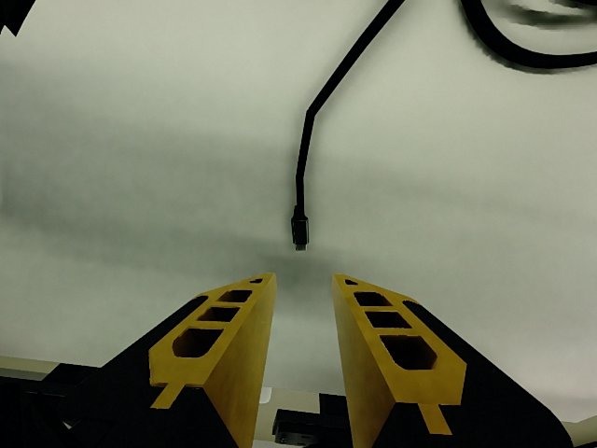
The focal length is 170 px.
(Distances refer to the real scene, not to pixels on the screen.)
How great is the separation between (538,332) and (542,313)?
31mm

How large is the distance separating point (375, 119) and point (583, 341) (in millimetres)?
296

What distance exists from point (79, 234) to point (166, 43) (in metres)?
0.145

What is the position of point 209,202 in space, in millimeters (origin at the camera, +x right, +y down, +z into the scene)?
(-58, -14, 112)

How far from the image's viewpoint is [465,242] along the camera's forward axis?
119 millimetres

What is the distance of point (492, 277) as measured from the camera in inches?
5.22

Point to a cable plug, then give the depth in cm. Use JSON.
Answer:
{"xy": [301, 230], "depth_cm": 11.0}

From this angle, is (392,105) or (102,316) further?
(102,316)

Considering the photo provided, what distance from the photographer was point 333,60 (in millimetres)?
77

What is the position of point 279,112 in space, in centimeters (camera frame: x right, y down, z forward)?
(-1.0, -5.6, 8.7)

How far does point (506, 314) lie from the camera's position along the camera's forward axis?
151mm

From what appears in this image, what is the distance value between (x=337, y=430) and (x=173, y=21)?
468 mm

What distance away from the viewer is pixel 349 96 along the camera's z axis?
8.3 centimetres

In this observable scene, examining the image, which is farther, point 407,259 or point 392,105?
point 407,259

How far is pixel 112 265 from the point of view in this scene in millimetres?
141

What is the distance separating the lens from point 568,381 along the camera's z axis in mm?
201

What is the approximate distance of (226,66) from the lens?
0.080 metres
